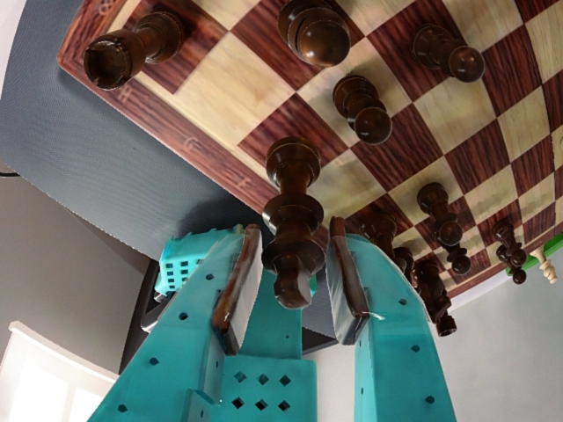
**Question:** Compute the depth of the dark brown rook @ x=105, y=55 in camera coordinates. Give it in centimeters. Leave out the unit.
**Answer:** 5

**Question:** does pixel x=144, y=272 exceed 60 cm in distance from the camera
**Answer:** yep

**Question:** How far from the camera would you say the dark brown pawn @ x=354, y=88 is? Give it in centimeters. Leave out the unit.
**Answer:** 8

